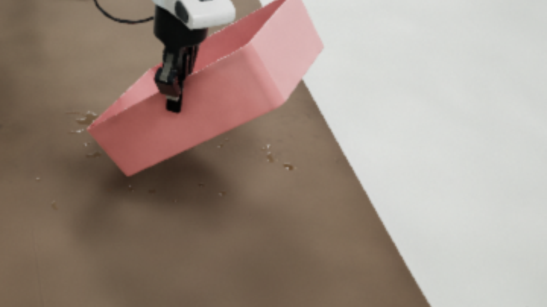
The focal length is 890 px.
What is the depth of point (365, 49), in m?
1.891
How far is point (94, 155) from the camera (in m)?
1.496
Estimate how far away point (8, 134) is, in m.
1.529
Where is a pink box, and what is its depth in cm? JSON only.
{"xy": [262, 55], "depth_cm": 120.6}
